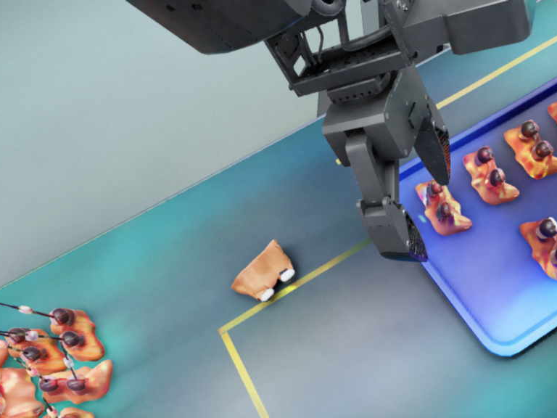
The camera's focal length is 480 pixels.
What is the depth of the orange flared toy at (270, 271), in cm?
55.1
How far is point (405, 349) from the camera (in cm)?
52.0
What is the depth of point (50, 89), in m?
1.888
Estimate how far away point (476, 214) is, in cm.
57.7
